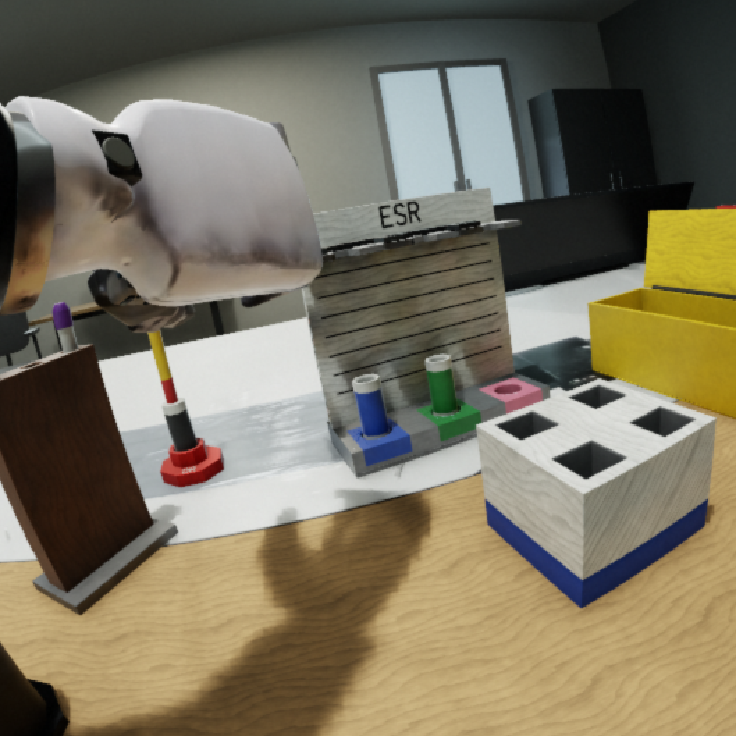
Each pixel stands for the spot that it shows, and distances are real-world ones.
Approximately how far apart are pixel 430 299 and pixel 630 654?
1.029 feet

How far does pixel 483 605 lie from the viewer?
222 millimetres

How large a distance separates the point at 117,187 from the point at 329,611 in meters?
0.217

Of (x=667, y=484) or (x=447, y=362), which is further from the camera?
(x=447, y=362)

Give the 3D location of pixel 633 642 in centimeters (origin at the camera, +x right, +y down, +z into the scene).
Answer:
(11.0, 12.2, 17.3)

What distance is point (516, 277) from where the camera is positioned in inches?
36.16

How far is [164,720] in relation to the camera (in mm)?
175

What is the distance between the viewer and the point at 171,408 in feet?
1.308

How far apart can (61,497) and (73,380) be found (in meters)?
0.072

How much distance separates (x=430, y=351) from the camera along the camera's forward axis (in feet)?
1.405

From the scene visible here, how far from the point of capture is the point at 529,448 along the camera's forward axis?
228mm

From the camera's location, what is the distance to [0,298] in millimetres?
96

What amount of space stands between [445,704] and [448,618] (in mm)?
52

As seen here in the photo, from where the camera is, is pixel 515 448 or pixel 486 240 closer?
pixel 515 448

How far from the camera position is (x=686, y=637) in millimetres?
163

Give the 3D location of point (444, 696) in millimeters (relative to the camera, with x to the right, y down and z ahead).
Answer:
(28, 136, 175)

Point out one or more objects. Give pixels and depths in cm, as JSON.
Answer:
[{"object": "dark brown holder", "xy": [60, 504], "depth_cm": 26.1}, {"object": "block", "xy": [564, 501], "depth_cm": 19.7}, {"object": "bin", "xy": [720, 319], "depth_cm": 37.8}]

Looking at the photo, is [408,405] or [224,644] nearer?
[224,644]
